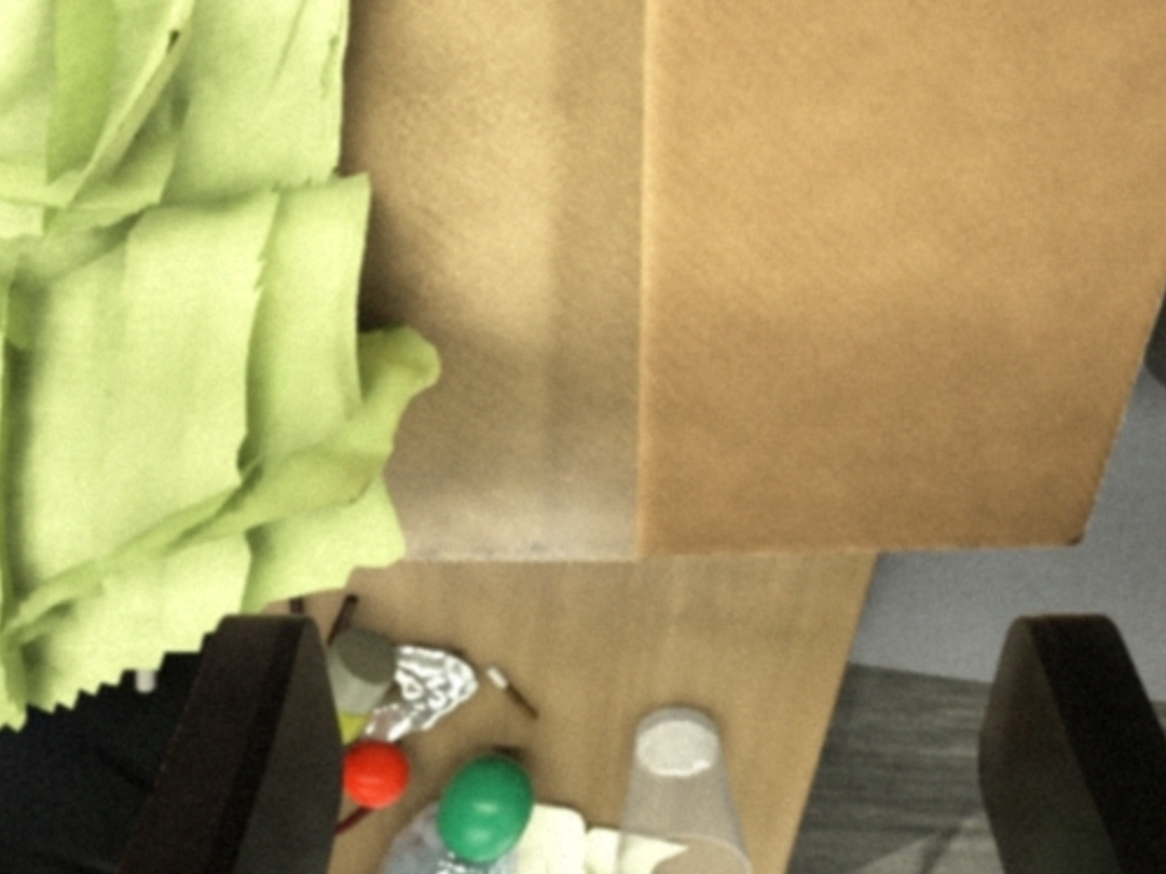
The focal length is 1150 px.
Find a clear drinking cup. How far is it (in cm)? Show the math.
Pixel: (705, 856)
Opposite edges: (623, 809), (736, 809)
Apparent size = 736 - 623 = 113 px
Actual size ≈ 7.0 cm
Distance from the camera = focal length × actual size / apparent size = 1150 × 7.0 / 113 = 71.2 cm
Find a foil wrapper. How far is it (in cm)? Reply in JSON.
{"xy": [443, 687], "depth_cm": 74.2}
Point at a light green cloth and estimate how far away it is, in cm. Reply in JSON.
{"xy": [202, 364], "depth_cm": 22.4}
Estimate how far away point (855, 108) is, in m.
0.25
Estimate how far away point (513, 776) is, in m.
0.76
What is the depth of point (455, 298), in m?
0.28
